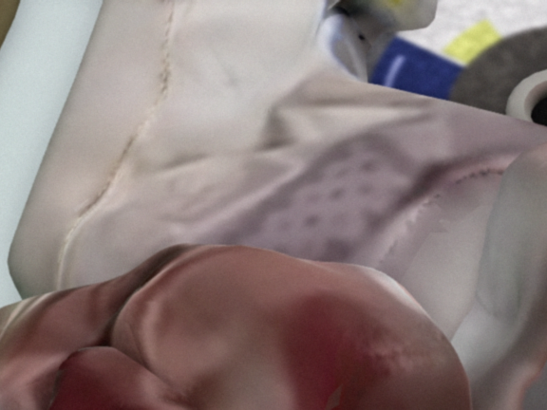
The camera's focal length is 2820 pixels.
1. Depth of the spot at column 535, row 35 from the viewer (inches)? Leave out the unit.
28.0
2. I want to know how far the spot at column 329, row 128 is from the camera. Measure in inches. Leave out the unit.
26.9
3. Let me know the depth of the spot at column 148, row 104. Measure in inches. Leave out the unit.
27.8
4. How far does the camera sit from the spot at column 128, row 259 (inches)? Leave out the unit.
26.1
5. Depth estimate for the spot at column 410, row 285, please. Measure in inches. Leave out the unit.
25.5
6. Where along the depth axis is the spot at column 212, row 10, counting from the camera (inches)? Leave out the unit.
28.0
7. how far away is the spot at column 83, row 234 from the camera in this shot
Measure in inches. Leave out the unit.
26.5
